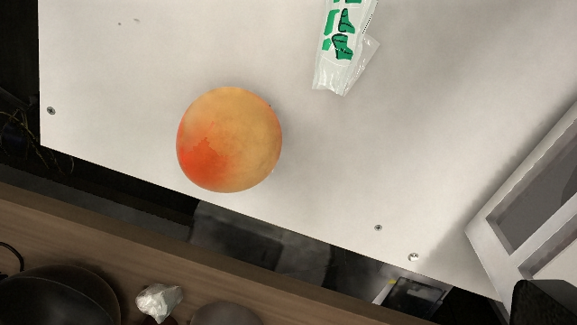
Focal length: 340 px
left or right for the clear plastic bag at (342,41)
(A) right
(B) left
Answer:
A
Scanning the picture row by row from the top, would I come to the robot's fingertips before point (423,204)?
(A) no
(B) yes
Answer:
A
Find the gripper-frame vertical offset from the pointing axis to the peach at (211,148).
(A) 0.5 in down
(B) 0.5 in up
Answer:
B
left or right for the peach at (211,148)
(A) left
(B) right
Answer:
A
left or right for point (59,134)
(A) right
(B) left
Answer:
B
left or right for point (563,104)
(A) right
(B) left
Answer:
A
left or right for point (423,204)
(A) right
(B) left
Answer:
A
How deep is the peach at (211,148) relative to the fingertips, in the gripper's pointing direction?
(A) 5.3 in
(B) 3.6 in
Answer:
A
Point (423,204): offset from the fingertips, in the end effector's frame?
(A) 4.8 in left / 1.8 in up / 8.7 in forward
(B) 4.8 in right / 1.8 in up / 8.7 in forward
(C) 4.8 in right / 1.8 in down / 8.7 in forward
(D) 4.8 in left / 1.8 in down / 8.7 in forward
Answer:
C
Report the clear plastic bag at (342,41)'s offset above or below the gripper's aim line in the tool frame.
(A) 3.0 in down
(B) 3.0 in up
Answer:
B
